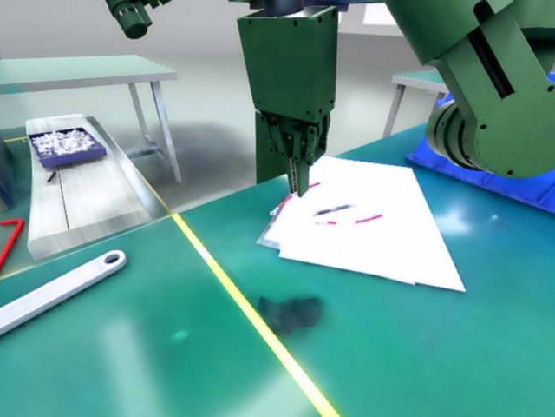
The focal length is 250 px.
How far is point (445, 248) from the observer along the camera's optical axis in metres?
0.351

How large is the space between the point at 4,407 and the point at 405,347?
1.127 ft

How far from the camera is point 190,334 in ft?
0.806

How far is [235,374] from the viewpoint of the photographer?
8.65 inches

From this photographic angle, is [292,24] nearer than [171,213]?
Yes

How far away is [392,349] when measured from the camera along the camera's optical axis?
243 mm

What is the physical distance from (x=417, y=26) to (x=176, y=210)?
172.6 cm

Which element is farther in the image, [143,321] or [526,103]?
[143,321]

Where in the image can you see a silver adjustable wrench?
(51, 290)

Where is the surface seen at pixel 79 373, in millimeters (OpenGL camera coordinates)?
(-172, -144, -215)

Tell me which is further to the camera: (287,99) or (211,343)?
(287,99)

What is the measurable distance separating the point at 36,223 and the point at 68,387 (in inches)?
8.95

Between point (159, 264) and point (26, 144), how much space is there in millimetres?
569

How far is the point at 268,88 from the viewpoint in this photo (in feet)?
0.922

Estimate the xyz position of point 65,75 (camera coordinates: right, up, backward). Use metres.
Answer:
(-1.098, 0.688, -1.277)

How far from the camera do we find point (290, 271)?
1.031ft

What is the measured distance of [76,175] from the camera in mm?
439

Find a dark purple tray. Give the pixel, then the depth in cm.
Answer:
(71, 157), 45.0 cm

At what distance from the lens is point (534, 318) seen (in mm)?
275
